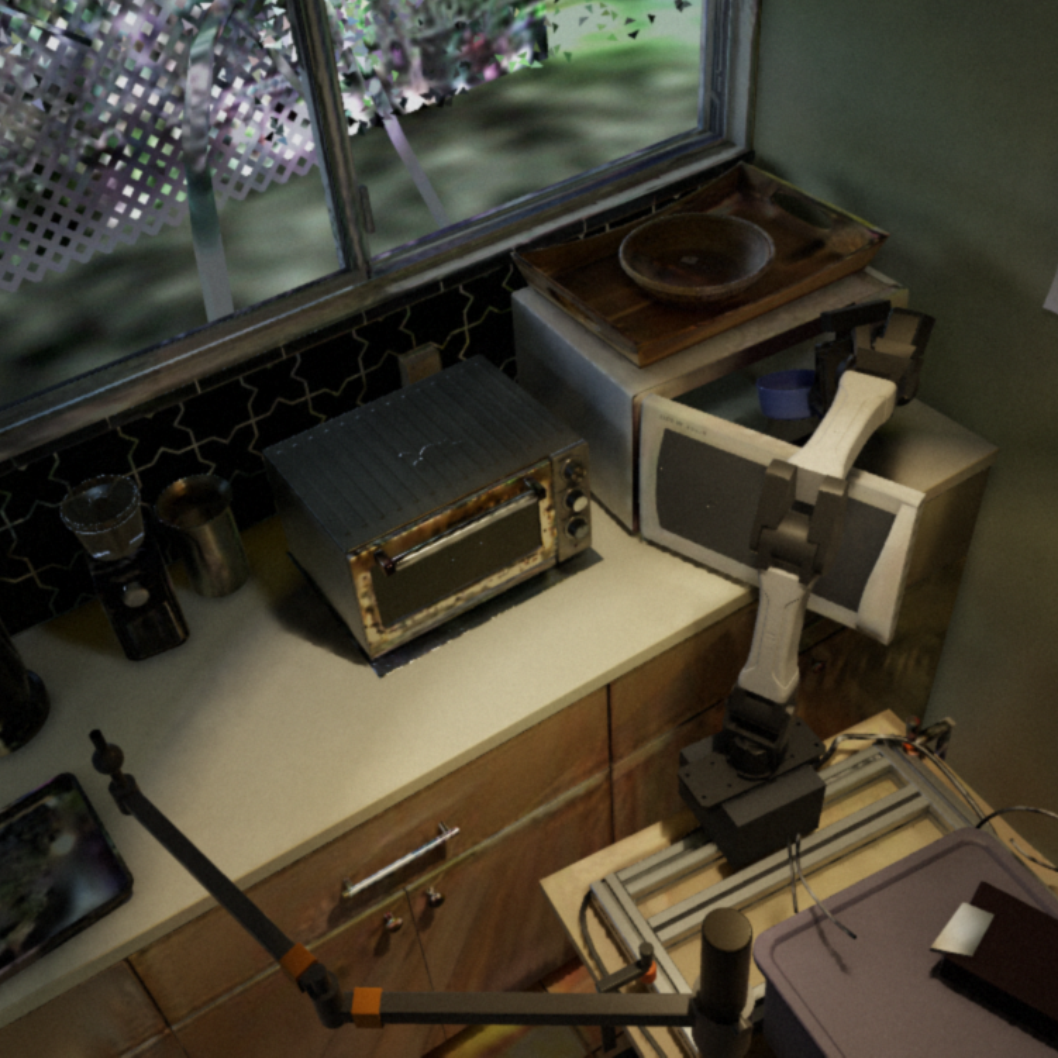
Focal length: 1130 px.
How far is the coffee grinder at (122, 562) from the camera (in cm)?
182.9
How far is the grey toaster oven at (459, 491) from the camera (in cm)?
185.7
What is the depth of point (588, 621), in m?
1.795
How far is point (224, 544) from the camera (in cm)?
187.5
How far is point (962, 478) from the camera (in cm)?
196.0
